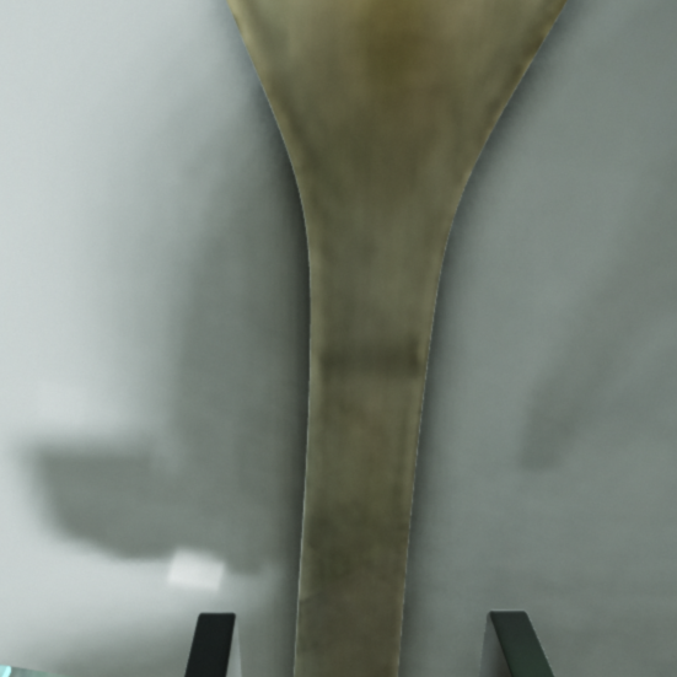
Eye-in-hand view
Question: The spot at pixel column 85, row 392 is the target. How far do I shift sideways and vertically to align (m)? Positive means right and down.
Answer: (-0.055, -0.047)

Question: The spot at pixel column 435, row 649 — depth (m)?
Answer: 0.165

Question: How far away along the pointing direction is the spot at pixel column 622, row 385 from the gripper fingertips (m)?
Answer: 0.016

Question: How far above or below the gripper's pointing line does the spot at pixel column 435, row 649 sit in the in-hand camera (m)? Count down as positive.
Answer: 0.035

